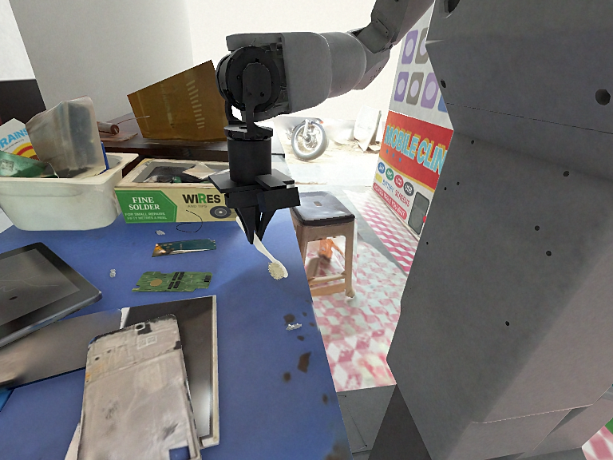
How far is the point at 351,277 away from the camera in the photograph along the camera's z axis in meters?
1.50

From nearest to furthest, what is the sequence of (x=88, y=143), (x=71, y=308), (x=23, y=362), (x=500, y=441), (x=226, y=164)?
(x=23, y=362), (x=71, y=308), (x=500, y=441), (x=88, y=143), (x=226, y=164)

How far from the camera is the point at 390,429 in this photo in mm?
521

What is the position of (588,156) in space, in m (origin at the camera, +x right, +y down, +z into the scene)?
(0.183, -0.047, 0.184)

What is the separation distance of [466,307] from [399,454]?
35.8 cm

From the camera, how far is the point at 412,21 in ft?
1.80

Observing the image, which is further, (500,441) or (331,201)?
(331,201)

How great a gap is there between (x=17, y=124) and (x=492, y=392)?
0.77 m

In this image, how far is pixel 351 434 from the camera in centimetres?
73.8

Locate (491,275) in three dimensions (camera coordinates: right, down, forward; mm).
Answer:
(178, 43, 272)

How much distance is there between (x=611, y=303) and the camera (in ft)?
0.73

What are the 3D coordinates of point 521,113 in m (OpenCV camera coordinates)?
(0.162, -0.088, 0.213)

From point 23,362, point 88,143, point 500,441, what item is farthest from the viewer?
point 88,143

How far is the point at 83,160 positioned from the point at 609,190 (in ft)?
2.01

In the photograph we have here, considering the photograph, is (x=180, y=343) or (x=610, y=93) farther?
(x=180, y=343)

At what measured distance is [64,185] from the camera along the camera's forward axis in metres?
0.44

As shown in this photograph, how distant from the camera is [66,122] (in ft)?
1.44

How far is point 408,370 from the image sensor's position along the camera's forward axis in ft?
1.39

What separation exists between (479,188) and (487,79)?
0.10 m

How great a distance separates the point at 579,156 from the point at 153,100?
77.0 centimetres

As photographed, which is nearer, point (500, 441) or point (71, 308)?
point (71, 308)

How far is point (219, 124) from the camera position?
0.73m

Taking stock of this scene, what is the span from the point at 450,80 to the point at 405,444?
539 millimetres
